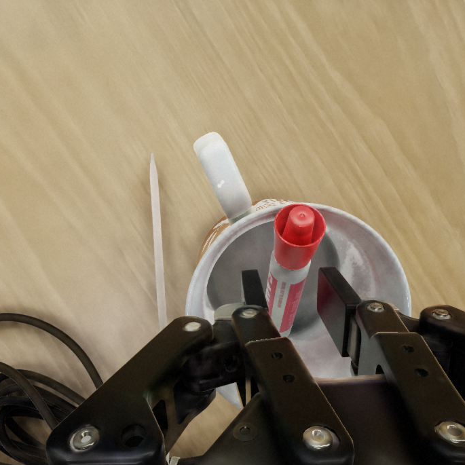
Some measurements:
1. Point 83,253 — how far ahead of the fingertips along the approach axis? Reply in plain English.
Point 83,253: 77 millimeters.
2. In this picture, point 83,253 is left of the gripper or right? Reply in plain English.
Left, as far as I can tell.
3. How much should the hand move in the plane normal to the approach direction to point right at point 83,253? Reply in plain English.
Shift 114 millimeters to the left and 12 millimeters down.
